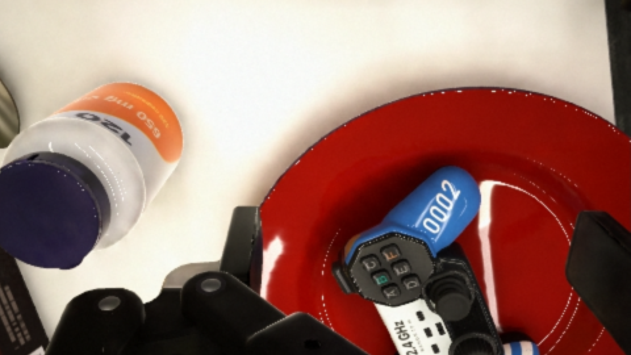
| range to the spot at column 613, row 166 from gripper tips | 188 millimetres. |
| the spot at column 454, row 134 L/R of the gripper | Right. |
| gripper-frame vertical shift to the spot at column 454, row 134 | Down by 18 millimetres. |
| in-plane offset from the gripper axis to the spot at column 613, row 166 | Right by 134 millimetres / down by 33 millimetres. |
